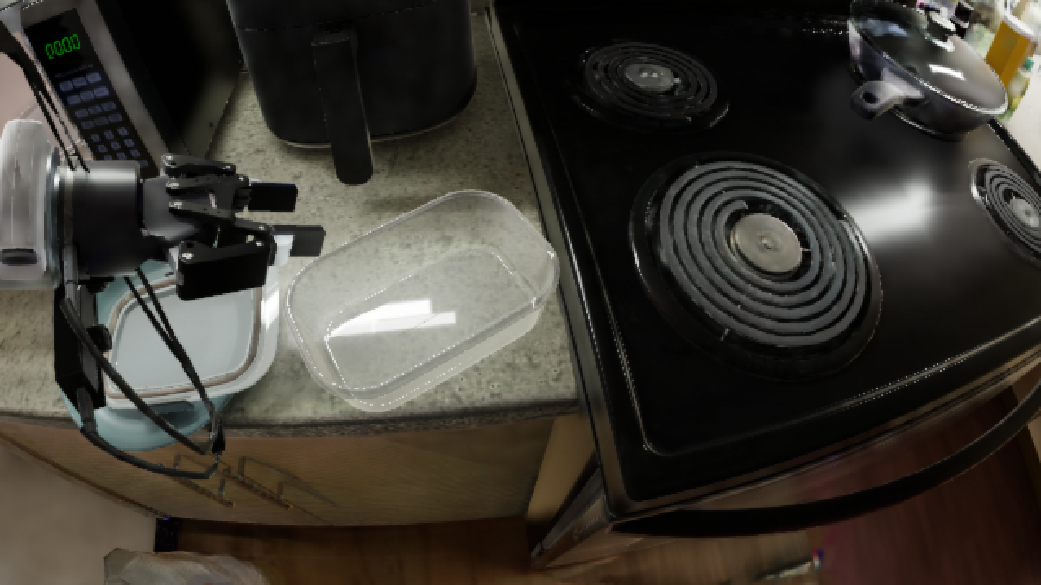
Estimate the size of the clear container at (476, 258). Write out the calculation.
Actual span ≈ 20.4 cm
Opposite edges: (303, 358), (544, 238)
Span in pixels = √((544 − 303)² + (358 − 238)²) = 269 px
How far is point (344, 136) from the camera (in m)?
0.467
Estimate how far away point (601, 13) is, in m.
0.618
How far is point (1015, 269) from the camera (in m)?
0.339
